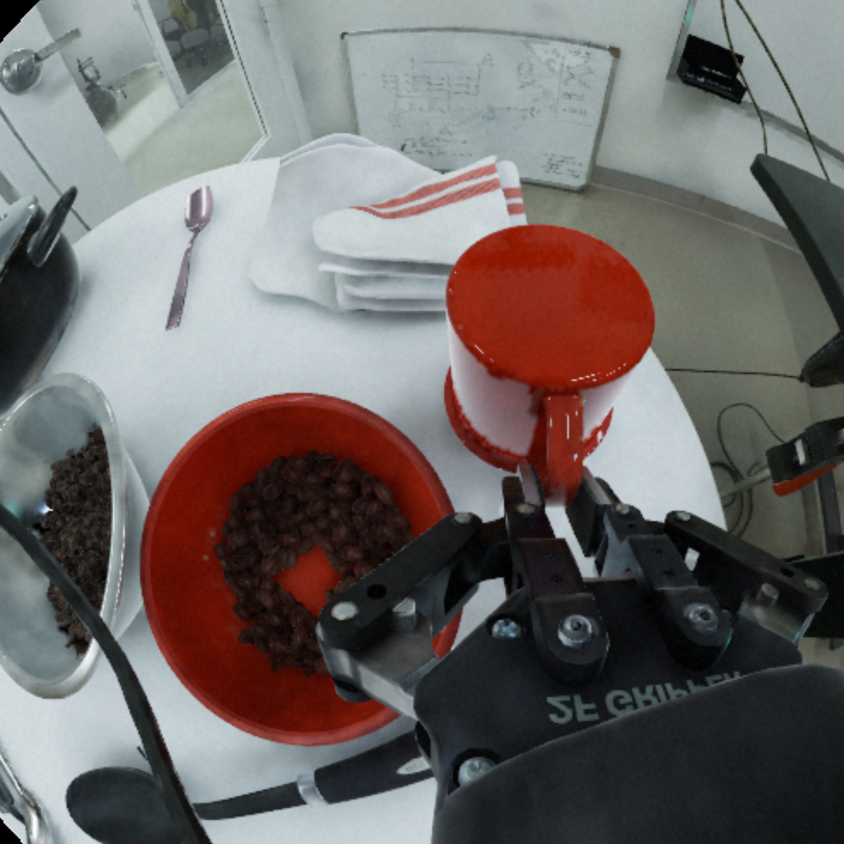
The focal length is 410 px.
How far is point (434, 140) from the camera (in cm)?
124.5
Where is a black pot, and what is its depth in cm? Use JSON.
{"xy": [40, 325], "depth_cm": 24.0}
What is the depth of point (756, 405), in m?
1.02
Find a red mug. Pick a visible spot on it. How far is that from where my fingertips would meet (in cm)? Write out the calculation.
Where the fingertips would meet: pixel (548, 486), depth ≈ 16.5 cm
Red mug: pixel (540, 289), depth ≈ 13.8 cm
Ahead = object depth - fingertip depth = 13.8 - 16.5 = -2.7 cm
Right of the fingertips ≈ -0.8 cm
Down from the fingertips ≈ -7.3 cm
Straight-line distance = √(ahead² + right² + down²) = √((-2.7)² + (-0.8)² + (-7.3)²) = 7.8 cm
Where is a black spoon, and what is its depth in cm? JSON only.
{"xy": [402, 761], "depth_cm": 15.1}
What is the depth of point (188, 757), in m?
0.16
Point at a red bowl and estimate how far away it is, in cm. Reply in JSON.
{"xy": [187, 552], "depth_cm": 18.2}
